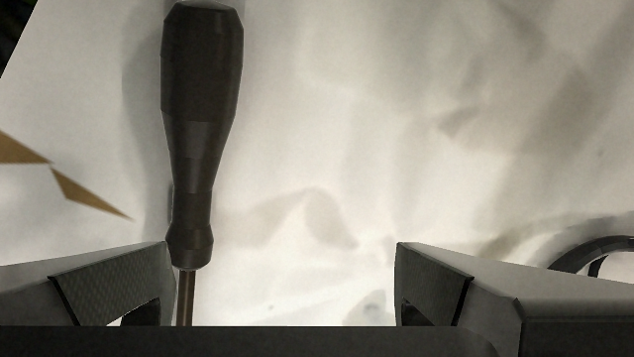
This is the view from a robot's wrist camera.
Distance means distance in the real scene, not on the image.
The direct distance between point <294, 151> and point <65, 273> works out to 6 inches.
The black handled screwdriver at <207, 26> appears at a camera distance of 8 inches.
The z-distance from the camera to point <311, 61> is 9 inches.
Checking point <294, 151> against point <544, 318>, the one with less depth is point <544, 318>.
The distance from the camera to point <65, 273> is 4 inches.
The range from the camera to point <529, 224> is 10 inches.
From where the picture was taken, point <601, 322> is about 3 inches away.
